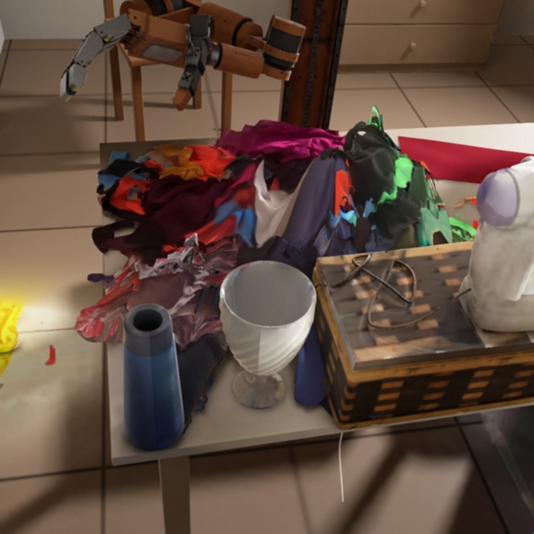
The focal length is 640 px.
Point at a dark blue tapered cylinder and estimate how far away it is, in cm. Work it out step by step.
Pixel: (155, 393)
Edges: (123, 378), (179, 377)
Apparent span = sqrt((179 - 123)^2 + (378 - 377)^2) = 56 px
True span: about 6.0 cm
Distance = focal length * true span / apparent span = 640 * 6.0 / 56 = 68.6 cm
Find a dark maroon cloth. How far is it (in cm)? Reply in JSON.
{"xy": [165, 213], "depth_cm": 103.4}
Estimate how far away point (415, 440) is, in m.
1.744
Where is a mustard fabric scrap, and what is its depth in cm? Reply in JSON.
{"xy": [185, 155], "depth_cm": 115.7}
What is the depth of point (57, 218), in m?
2.317
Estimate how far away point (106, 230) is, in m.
1.026
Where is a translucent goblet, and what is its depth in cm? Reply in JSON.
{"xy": [269, 311], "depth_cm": 78.5}
